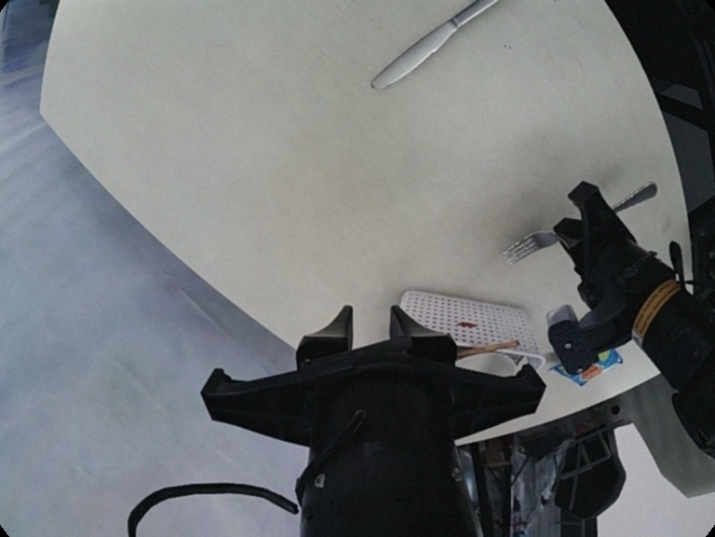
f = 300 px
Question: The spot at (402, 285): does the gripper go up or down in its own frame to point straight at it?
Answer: down

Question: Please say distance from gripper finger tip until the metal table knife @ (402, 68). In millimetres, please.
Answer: approx. 233 mm

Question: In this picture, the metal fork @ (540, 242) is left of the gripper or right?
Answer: right

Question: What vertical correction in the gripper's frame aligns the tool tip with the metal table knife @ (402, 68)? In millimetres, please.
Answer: 201 mm up

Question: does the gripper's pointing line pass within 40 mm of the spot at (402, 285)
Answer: nope

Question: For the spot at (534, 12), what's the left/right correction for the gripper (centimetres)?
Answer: 15.5 cm right

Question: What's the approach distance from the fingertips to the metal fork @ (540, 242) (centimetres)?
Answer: approx. 10.8 cm

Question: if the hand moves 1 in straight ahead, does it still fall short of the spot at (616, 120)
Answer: yep

